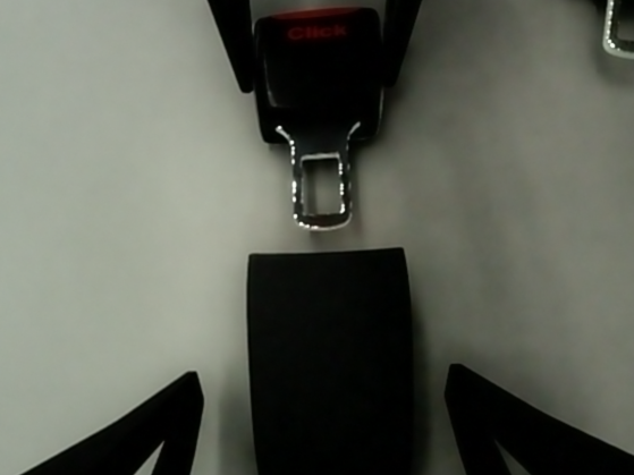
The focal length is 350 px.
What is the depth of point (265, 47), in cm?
12.7
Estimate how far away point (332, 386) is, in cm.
10.0
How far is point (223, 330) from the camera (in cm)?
13.7
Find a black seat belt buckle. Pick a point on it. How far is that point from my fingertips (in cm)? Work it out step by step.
Where the fingertips would meet: at (321, 382), depth ≈ 11.5 cm
Black seat belt buckle: at (328, 448), depth ≈ 10.1 cm
Ahead = object depth - fingertip depth = 10.1 - 11.5 = -1.4 cm
Right of the fingertips ≈ 0.1 cm
Down from the fingertips ≈ 1.5 cm
Distance = sqrt(ahead^2 + right^2 + down^2) = sqrt((-1.4)^2 + 0.1^2 + 1.5^2) = 2.1 cm
